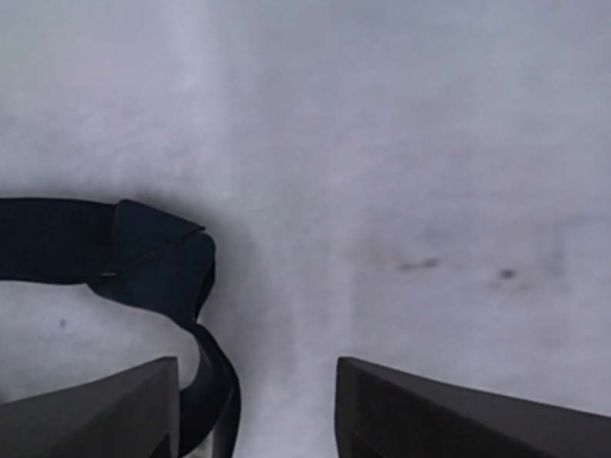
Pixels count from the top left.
What is the fingertip distance to the surface at <214, 260>? Tell me briefly.
Distance from the fingertips to the surface at <214, 260>: 0.024 m.

How far back from the lens is the surface at <222, 423>? Answer in a sentence.
Relative to the camera, the surface at <222, 423> sits at a depth of 0.117 m.

Where do I need to move, side to side and up and down, to be pointing at the surface at <222, 423>? Answer in a sentence.
Aligning the claw with the surface at <222, 423> in the gripper's own frame takes 0.006 m left and 0.011 m down.

